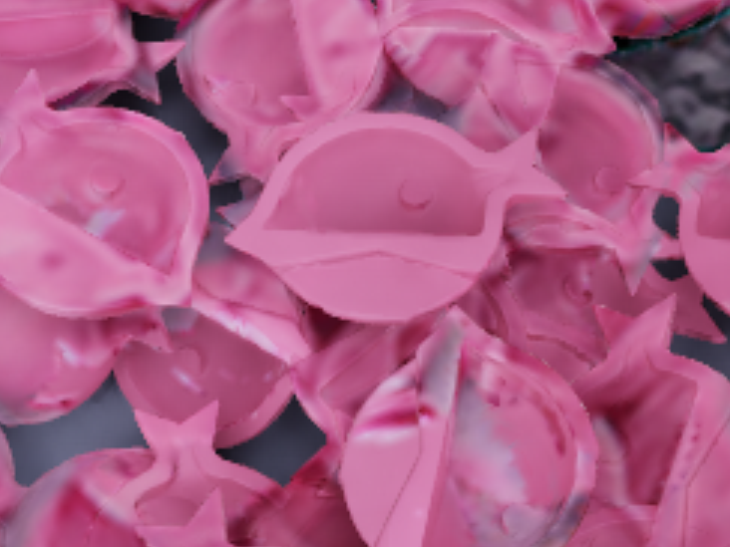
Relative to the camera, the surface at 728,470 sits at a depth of twenty-four centimetres.
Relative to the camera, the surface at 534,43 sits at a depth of twenty-eight centimetres.
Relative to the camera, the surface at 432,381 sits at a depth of twenty-four centimetres.
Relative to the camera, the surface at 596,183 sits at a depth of twenty-eight centimetres.
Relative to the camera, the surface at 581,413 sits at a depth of twenty-three centimetres.
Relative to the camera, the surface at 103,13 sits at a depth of twenty-nine centimetres.
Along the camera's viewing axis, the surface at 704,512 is twenty-four centimetres out.
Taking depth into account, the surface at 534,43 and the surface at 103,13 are seven centimetres apart.
